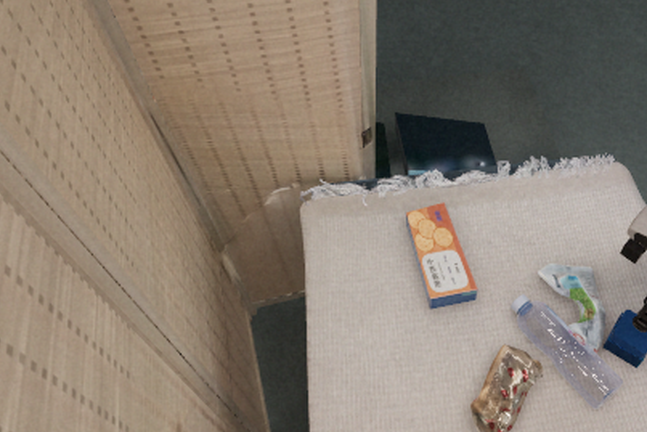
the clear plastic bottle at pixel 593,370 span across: 5.8 centimetres
